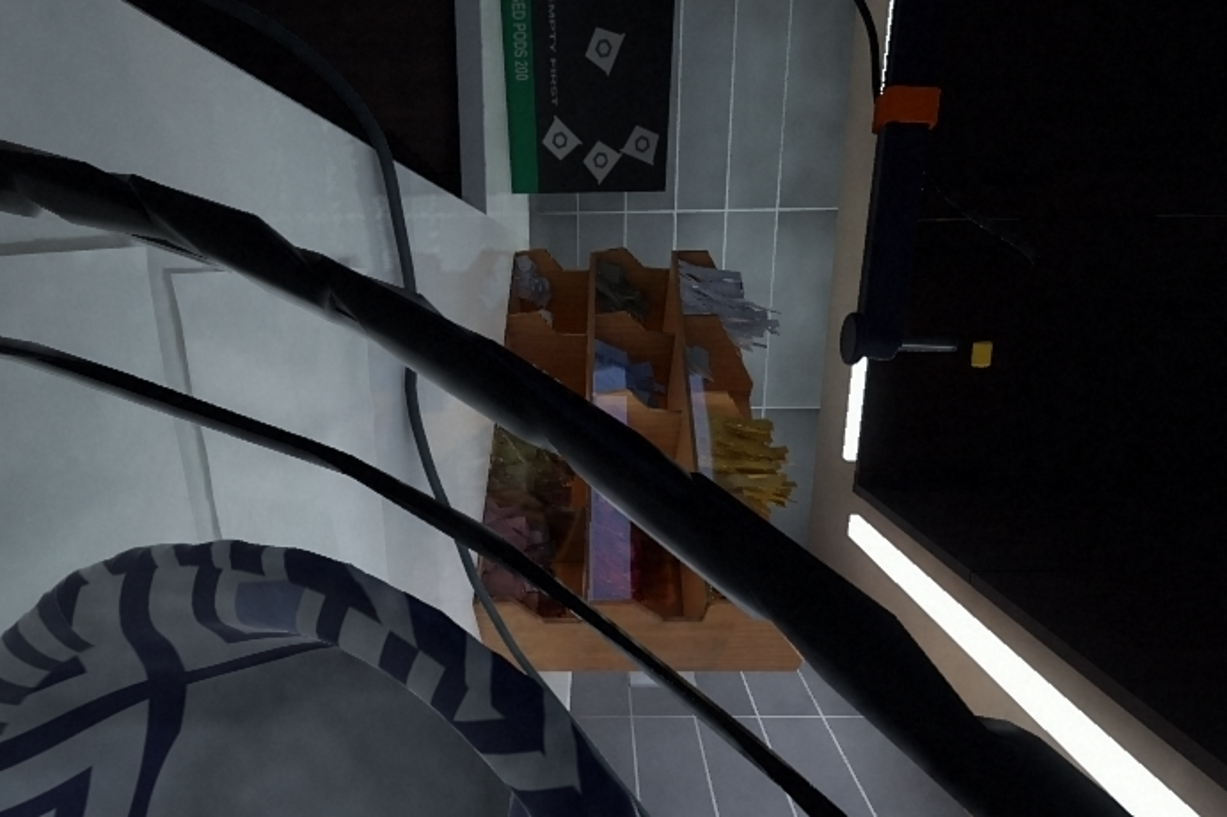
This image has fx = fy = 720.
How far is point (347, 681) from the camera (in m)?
0.136
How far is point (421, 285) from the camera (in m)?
0.579
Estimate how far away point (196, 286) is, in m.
0.248
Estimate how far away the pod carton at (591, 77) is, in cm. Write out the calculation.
Actual size ≈ 25.3 cm
Opposite edges: (504, 80), (671, 76)
Apparent size = √((671 − 504)² + (80 − 76)²) = 167 px
Depth = focal length × actual size ÷ apparent size = 720 × 25.3 ÷ 167 = 109.1 cm
